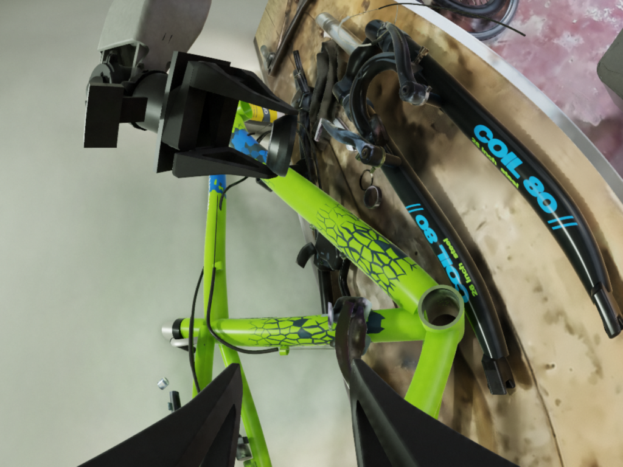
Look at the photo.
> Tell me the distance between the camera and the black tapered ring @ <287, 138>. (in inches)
Approximately 8.2 inches.
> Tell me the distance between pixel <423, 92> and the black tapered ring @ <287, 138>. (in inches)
Approximately 5.9 inches.
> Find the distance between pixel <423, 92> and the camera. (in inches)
Approximately 10.6 inches.
